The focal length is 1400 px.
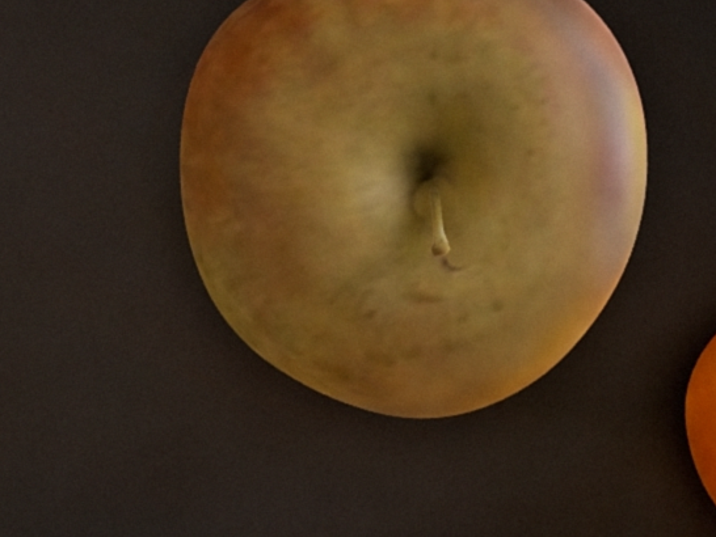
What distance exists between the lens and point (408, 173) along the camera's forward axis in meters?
0.212

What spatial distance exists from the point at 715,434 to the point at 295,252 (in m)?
0.082

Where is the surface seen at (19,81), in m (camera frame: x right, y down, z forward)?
(-0.063, -0.035, 0.269)

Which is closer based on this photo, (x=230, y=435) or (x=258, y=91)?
(x=258, y=91)

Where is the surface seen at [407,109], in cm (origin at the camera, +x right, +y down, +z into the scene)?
(0.7, -2.3, 20.7)

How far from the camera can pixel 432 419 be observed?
0.858 ft

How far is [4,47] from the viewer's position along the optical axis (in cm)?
26.9

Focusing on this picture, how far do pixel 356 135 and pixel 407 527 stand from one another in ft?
0.285

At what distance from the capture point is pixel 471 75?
0.203 meters

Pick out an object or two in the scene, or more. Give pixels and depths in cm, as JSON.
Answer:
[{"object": "apple", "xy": [397, 111], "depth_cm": 20.7}]

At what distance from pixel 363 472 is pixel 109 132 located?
79mm

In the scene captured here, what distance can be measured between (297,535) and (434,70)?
0.323 feet

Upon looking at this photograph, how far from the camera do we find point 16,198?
0.874 ft

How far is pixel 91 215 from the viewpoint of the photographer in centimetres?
26.6

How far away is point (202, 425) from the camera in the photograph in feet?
0.859

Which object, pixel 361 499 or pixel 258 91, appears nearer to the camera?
pixel 258 91

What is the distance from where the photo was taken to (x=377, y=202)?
0.207 metres
